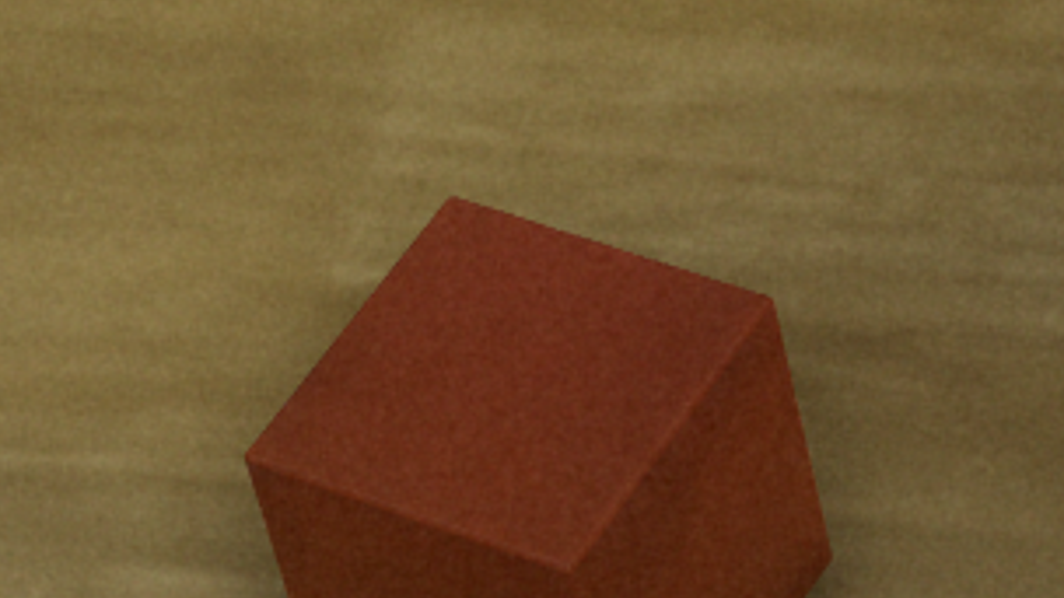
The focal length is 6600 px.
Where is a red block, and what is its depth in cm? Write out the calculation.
Position in the image: (635, 410)
Edges: (245, 454), (808, 454)
Apparent size = 808 − 245 = 563 px
Actual size ≈ 3.8 cm
Distance = focal length × actual size / apparent size = 6600 × 3.8 / 563 = 44.5 cm
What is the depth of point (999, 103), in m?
0.465
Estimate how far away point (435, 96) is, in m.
0.479
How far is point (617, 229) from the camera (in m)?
0.465
